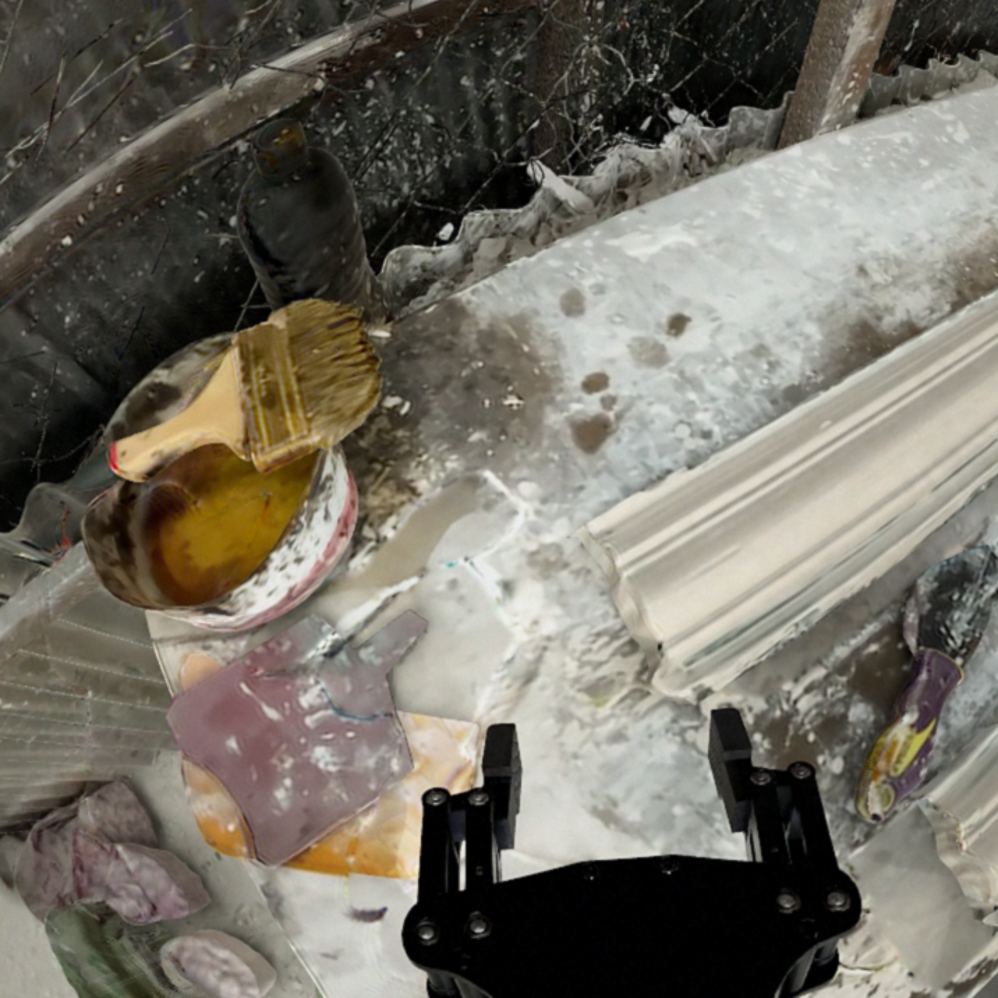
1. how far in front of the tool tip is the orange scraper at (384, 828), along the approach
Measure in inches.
Approx. 3.4 inches.
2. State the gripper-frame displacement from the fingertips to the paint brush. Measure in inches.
Left: 6.6 inches, then up: 3.0 inches, then forward: 6.5 inches.
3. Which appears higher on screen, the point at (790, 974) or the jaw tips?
The jaw tips.
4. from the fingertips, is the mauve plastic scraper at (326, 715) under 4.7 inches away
No.
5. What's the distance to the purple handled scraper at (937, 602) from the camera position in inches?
Approx. 13.1 inches.
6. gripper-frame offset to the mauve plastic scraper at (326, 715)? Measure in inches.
Left: 5.6 inches, then down: 3.6 inches, then forward: 4.8 inches.
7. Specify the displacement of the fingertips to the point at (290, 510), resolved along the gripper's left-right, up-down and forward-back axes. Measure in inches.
Left: 6.7 inches, then up: 0.0 inches, then forward: 7.5 inches.
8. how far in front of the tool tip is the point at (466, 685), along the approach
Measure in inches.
Approx. 5.5 inches.
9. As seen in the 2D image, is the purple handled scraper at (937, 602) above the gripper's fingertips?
Yes.
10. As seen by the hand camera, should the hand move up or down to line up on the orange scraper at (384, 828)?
Down.
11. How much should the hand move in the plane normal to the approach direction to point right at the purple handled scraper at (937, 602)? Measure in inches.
Right: 7.7 inches, then down: 1.7 inches.
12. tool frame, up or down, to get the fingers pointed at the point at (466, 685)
Down.
